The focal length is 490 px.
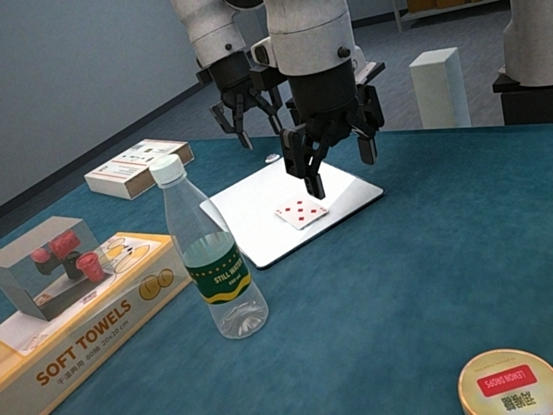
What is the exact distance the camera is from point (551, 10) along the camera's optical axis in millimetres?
747

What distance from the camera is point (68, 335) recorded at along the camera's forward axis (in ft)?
1.86

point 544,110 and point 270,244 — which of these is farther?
point 544,110

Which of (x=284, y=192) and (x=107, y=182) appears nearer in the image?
(x=284, y=192)

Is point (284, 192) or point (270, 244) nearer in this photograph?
point (270, 244)

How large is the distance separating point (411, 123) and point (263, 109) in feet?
6.12

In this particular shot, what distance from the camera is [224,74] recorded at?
868 mm

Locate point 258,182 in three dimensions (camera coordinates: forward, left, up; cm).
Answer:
(88.3, 3.2, 4.4)

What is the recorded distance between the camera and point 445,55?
103.4 centimetres

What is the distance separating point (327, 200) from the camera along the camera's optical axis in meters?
0.74

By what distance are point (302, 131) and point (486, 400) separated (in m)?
0.33

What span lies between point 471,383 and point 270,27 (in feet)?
1.27

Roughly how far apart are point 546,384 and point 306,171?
327 millimetres

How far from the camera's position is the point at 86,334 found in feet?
1.91

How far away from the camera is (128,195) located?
1.05 meters

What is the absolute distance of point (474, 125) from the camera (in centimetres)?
235.6

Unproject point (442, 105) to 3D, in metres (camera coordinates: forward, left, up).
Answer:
(1.067, -0.362, 0.224)
